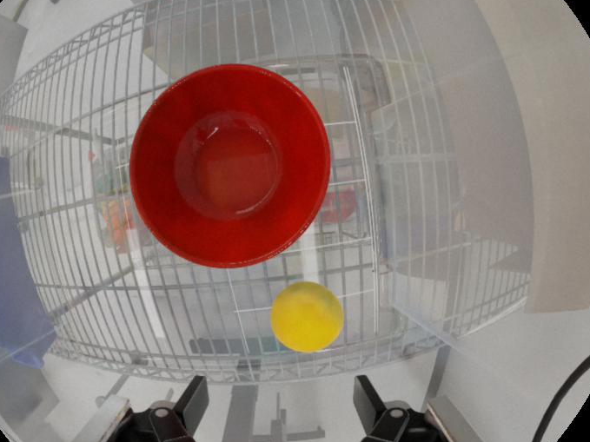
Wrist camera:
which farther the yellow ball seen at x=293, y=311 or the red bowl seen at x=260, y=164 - The red bowl
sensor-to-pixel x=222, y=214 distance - 22.1 cm
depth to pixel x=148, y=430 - 6.1 cm
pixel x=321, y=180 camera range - 17.3 cm
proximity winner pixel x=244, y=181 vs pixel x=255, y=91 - Pixel x=255, y=91
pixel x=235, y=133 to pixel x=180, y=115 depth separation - 3.2 cm
